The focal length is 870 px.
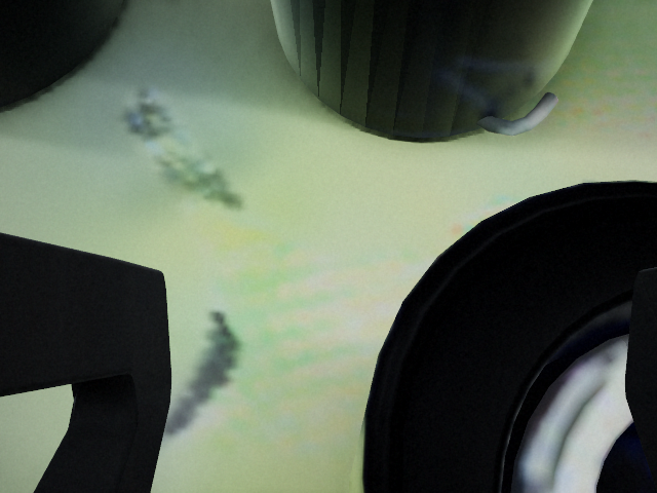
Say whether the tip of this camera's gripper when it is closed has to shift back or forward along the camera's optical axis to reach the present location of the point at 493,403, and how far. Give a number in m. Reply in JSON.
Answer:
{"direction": "forward", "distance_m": 0.019}

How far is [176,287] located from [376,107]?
0.07 m

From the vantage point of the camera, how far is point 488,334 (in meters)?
0.12

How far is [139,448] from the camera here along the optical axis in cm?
8.0

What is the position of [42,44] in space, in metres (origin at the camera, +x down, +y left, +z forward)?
(-0.055, 0.078, 0.238)

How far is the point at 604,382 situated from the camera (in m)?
0.13

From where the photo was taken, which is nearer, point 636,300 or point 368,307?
point 636,300

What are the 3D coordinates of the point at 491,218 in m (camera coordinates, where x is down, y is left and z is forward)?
(-0.004, -0.022, 0.115)

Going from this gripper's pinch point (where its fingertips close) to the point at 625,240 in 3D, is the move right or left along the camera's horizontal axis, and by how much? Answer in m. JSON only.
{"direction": "right", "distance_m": 0.033}

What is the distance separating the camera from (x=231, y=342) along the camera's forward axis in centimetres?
23.0

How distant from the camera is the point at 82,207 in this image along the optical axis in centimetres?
24.3

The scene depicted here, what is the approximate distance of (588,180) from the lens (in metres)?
0.24

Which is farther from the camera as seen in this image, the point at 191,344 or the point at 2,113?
the point at 2,113

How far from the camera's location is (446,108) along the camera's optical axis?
0.759 feet

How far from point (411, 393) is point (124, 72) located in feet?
0.58

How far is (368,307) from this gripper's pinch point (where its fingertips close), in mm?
139

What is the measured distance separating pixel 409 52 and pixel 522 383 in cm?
11.6

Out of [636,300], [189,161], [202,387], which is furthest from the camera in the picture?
[189,161]

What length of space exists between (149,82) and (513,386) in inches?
6.90

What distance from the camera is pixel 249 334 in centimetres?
23.1

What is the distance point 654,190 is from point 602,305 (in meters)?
0.02

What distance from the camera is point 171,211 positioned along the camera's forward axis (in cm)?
24.2

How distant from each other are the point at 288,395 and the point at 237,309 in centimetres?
2.7

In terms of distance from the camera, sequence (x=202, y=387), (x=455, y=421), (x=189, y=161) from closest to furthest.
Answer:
(x=455, y=421) → (x=202, y=387) → (x=189, y=161)

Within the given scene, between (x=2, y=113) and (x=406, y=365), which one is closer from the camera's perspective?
(x=406, y=365)

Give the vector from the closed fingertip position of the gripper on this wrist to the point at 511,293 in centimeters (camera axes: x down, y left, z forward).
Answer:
(-0.3, -1.7, 2.3)

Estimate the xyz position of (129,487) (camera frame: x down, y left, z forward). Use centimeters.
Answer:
(2.1, 1.8, 7.8)
